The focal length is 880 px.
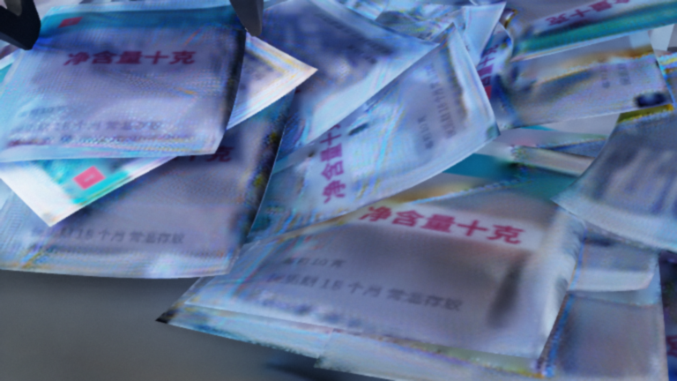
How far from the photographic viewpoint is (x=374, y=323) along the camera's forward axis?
0.768 feet

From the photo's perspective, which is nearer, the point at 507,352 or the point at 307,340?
the point at 507,352

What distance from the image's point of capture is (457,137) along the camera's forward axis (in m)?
0.28

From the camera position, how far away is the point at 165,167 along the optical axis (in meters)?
0.28

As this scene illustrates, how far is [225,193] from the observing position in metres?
0.27

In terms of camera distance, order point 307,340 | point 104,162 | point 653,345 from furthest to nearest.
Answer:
point 104,162 > point 307,340 > point 653,345

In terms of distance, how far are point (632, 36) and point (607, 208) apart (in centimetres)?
7.7

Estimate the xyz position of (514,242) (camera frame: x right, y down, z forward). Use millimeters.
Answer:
(50, 15, 249)

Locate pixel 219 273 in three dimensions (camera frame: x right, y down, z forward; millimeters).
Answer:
(-33, 23, 247)

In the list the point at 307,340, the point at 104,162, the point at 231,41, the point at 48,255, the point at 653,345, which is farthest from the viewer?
the point at 231,41

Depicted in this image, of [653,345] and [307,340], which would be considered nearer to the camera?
[653,345]

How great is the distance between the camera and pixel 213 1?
346 mm

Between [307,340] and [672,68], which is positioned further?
[672,68]

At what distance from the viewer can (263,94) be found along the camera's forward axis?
1.001 feet

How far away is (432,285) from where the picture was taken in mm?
240

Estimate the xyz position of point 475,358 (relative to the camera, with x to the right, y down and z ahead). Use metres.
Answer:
(0.035, 0.042, 0.223)

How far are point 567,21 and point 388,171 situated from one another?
0.275ft

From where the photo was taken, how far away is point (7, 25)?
314 mm

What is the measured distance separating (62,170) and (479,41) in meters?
0.15

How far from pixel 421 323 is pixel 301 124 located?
100 millimetres

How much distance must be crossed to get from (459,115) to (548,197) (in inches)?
1.60

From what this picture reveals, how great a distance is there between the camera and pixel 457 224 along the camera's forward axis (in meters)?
0.26

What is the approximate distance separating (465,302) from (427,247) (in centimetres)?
2.5
